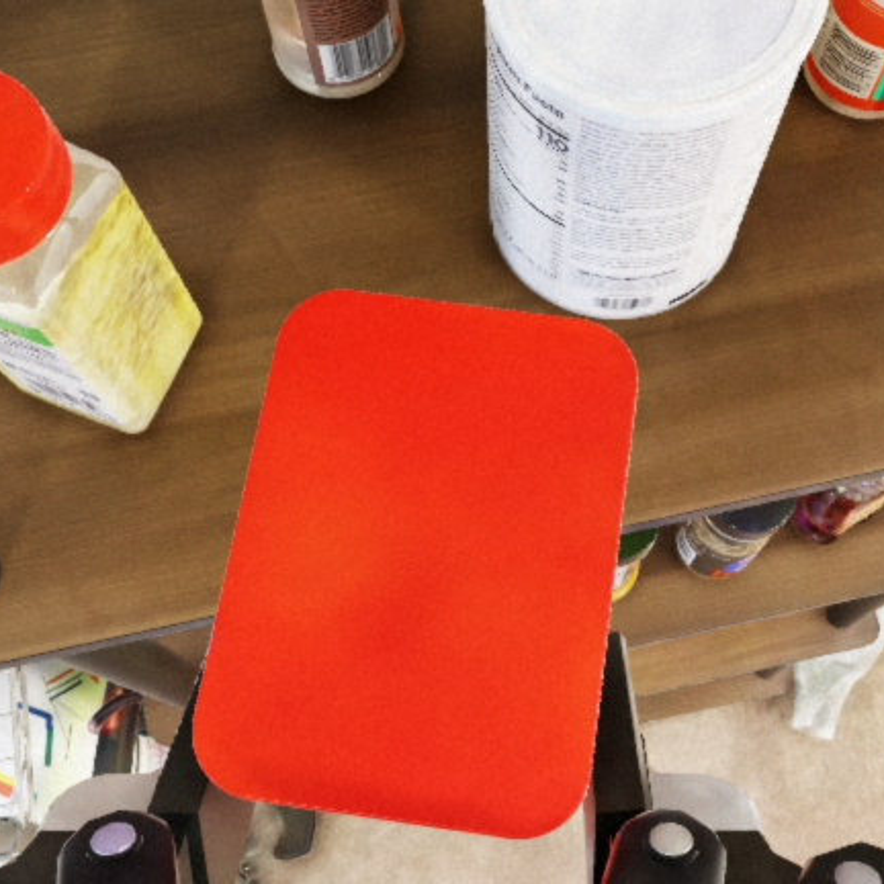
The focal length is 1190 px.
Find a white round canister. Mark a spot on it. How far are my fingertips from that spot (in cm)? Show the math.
Where the fingertips would meet: at (422, 677), depth ≈ 17.3 cm
White round canister: at (602, 254), depth ≈ 42.1 cm
Ahead = object depth - fingertip depth = 42.1 - 17.3 = 24.8 cm
Right of the fingertips ≈ 4.7 cm
Down from the fingertips ≈ -10.0 cm
Total distance = √(ahead² + right² + down²) = √(24.8² + 4.7² + (-10.0)²) = 27.2 cm
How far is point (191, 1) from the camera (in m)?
0.52
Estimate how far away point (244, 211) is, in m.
0.48
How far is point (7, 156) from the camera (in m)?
0.33
